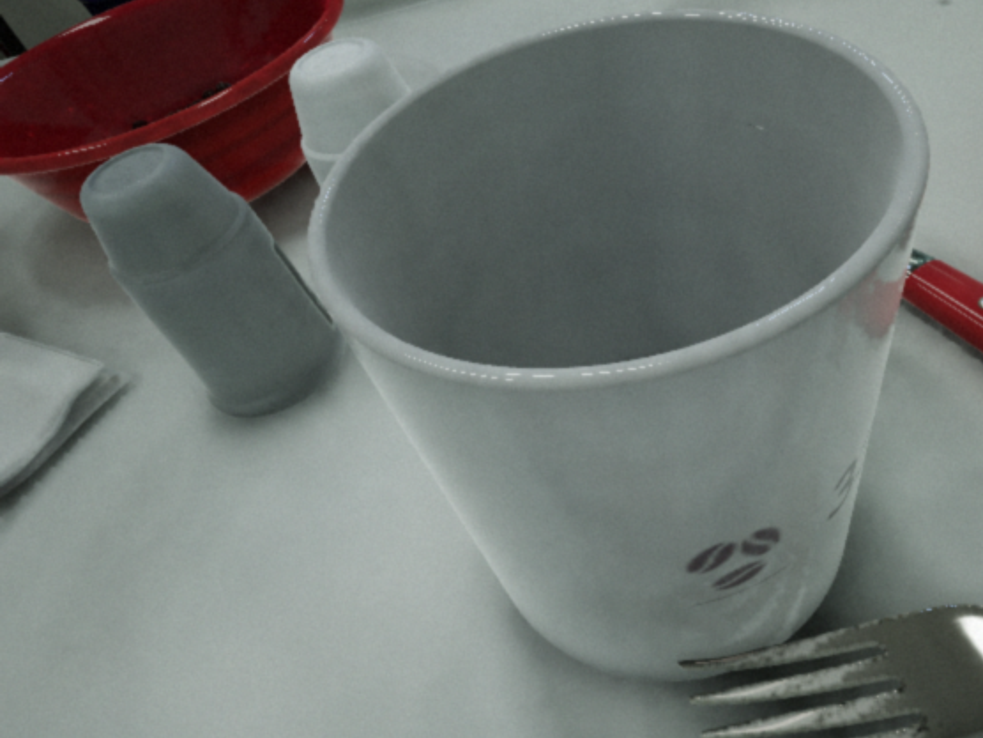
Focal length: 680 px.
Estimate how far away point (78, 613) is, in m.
0.171
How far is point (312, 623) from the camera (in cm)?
15.7
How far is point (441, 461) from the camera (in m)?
0.089
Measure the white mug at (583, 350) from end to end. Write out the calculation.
Physical size ≈ 10.7 cm
Edges: (523, 617), (661, 11)
Size in pixels = sqrt((661 - 523)^2 + (617 - 11)^2) = 622 px
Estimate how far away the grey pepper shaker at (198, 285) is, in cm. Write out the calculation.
Physical size ≈ 3.8 cm
Edges: (151, 322), (268, 231)
Size in pixels = sqrt((268 - 151)^2 + (322 - 231)^2) = 148 px
Distance from the camera = focal length * physical size / size in pixels = 680 * 3.8 / 148 = 17.5 cm
